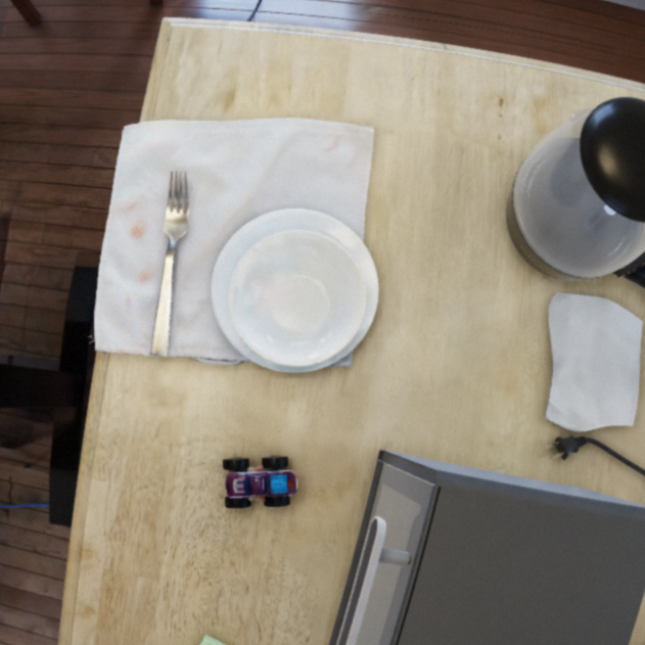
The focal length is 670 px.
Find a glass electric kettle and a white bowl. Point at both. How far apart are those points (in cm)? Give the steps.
Glass electric kettle: at (632, 155), depth: about 47.2 cm
White bowl: at (317, 292), depth: about 69.5 cm
Offset in the image plane: about 26.4 cm
Depth offset = 69.5 - 47.2 = 22.3 cm
Straight-line distance = sqrt(offset in the image plane^2 + depth offset^2) = sqrt(26.4^2 + 22.3^2) = 34.6 cm
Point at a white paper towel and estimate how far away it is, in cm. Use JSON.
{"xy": [610, 354], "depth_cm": 63.9}
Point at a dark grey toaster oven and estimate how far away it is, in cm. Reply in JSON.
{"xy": [457, 588], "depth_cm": 45.3}
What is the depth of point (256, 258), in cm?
67.7
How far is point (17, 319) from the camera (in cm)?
168.9
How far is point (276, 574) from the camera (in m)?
0.664
